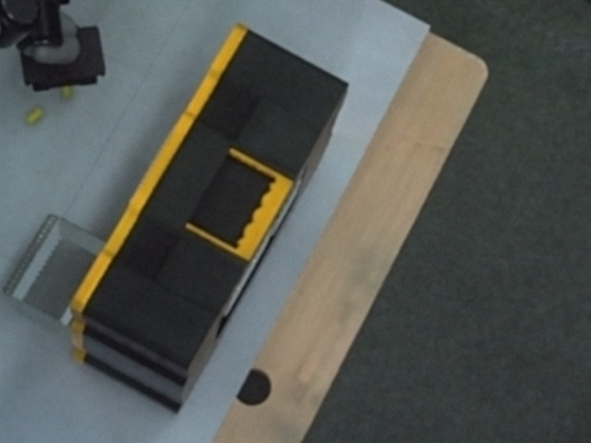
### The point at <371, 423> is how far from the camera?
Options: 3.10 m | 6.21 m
3.10 m

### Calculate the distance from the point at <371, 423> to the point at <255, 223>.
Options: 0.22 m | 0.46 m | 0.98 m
0.98 m

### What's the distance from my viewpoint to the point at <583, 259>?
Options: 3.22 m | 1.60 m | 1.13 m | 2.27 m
3.22 m

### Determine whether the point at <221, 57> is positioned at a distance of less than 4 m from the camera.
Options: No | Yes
Yes

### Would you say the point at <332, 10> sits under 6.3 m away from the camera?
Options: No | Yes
Yes

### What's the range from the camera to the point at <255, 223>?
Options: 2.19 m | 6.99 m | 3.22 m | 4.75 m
2.19 m

